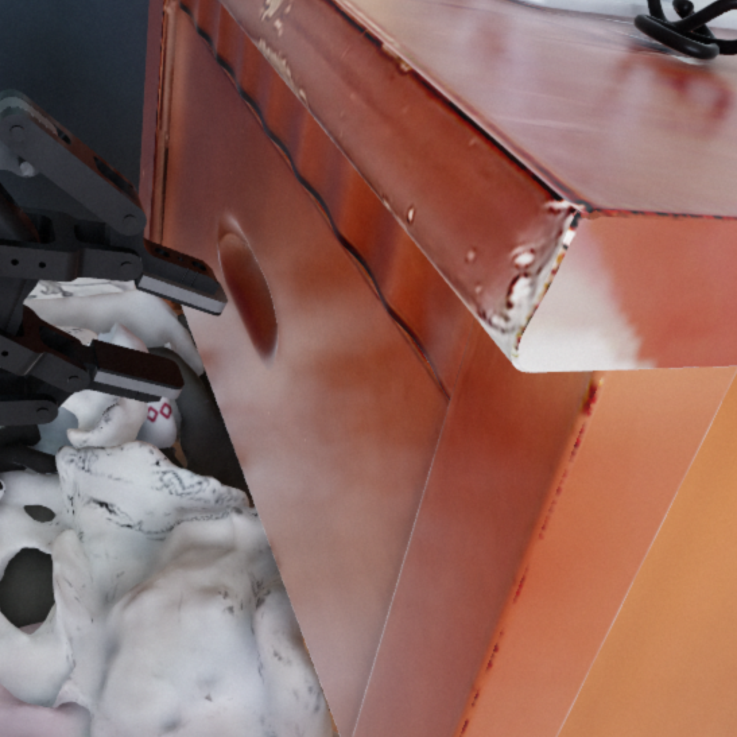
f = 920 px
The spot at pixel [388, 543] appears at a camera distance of twenty-seven centimetres.
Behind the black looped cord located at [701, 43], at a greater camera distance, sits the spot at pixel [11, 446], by twenty-two centimetres.
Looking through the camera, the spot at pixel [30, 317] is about thirty-eight centimetres away.
